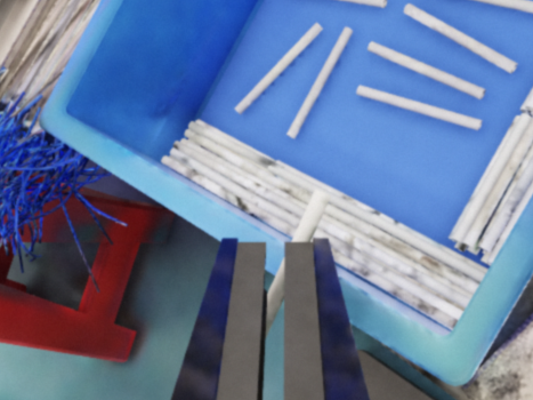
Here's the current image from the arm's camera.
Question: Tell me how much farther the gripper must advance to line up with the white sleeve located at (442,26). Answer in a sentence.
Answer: The gripper's remaining advance to be level with the white sleeve located at (442,26) is 15.7 centimeters.

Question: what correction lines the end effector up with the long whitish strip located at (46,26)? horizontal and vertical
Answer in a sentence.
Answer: For a straight-on approach to the long whitish strip located at (46,26), shift the end effector 12.8 centimeters left and 2.6 centimeters up.

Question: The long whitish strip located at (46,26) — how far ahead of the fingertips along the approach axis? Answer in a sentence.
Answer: Depth-wise, along the approach, the long whitish strip located at (46,26) lies in front of the fingers by 19.8 centimeters.

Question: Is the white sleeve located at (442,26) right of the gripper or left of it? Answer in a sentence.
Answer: To center on the white sleeve located at (442,26), the arm must translate right.

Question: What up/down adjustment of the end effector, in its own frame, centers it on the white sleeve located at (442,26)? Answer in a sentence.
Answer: Relative to where the jaws point in the wrist view, the white sleeve located at (442,26) is 3.4 centimeters up.

